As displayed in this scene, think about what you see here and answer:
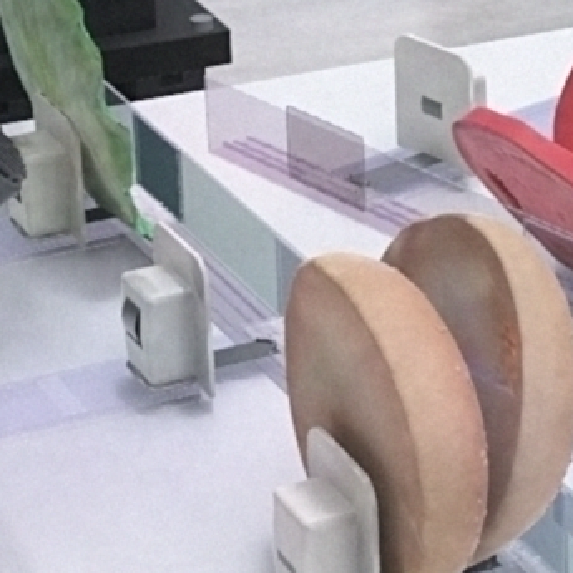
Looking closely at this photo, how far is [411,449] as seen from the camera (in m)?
0.757

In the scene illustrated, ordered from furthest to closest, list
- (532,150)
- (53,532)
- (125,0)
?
(125,0) > (532,150) > (53,532)

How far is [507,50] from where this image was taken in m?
1.203

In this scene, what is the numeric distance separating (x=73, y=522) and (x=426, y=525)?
140 millimetres

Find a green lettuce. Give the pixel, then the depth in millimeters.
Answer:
[52,40], 1008 millimeters

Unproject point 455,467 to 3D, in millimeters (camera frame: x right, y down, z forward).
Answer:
(42, 45, 757)

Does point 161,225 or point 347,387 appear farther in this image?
point 161,225

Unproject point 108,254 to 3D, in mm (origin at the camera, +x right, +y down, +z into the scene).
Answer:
(-60, -11, 1035)

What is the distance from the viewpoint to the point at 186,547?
33.36 inches

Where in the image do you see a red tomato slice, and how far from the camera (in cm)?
(497, 140), 93.4 cm

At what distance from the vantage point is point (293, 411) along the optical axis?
837mm

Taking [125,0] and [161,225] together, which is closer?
[161,225]

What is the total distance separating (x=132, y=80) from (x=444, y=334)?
45.5 centimetres

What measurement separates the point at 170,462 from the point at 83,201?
158 millimetres

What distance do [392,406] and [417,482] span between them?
2.0cm

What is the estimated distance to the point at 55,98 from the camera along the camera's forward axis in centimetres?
102.8

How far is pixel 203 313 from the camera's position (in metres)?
0.914

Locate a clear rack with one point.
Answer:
(319, 168)

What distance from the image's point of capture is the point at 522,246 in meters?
0.785

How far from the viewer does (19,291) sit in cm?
101.0
